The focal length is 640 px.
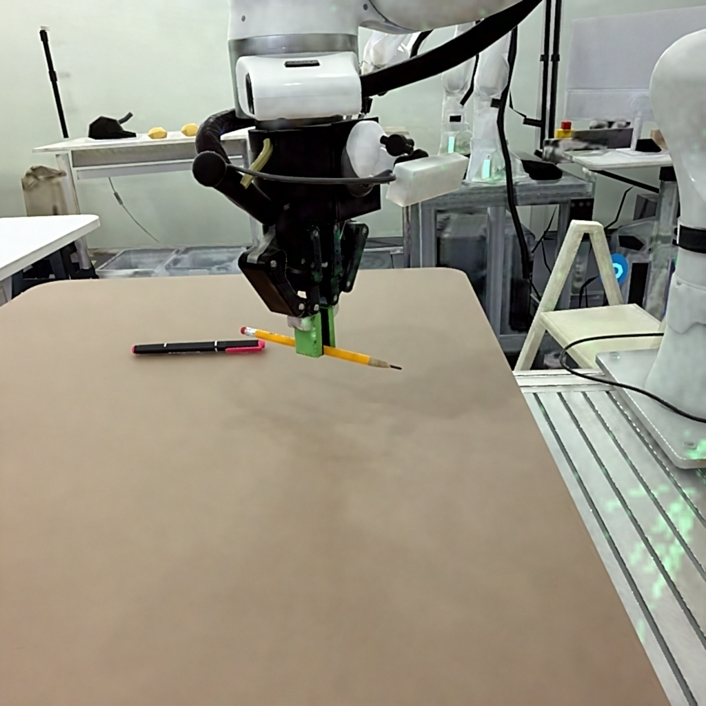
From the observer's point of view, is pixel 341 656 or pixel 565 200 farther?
pixel 565 200

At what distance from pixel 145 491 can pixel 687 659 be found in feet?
1.28

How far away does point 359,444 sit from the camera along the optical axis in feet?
1.55

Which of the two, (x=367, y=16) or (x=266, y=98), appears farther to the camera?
(x=367, y=16)

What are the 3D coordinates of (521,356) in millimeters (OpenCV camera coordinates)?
(348, 8, 1320)

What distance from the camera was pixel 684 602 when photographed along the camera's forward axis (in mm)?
491

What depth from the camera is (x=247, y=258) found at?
1.456 ft

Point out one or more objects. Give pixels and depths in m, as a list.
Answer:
- step ladder (590,322): 1.149 m
- black marker (159,347): 0.640 m
- yellow pencil (359,358): 0.495 m

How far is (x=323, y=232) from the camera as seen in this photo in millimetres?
481

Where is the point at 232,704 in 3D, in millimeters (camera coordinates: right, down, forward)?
(-53, 154, 280)

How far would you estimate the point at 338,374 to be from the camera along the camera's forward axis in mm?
584

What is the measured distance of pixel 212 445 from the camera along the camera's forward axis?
48.0 cm

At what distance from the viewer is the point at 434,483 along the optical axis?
424 mm

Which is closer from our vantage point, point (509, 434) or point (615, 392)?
point (509, 434)

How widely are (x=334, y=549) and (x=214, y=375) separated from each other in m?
0.27

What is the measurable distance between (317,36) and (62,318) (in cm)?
51.1

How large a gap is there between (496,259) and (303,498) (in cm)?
206.2

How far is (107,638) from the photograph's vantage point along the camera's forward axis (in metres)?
0.32
